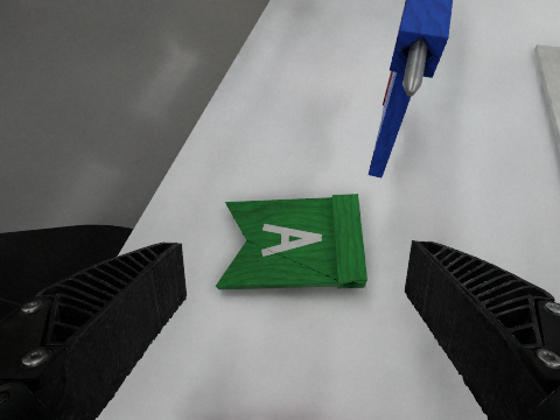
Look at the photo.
* **the spot at pixel (x=394, y=321) range from camera:** 17.5 centimeters
* **farther target (the metal rod located at (x=418, y=57), the pennant located at (x=322, y=231)):** the pennant
* **direct distance the spot at pixel (x=394, y=321)–the metal rod located at (x=418, y=57):** 13.5 centimeters
* **the spot at pixel (x=410, y=266) to the pennant located at (x=322, y=231) dist:** 6.5 centimeters
* **more distant of the spot at pixel (x=195, y=238) / the spot at pixel (x=315, y=43):** the spot at pixel (x=315, y=43)
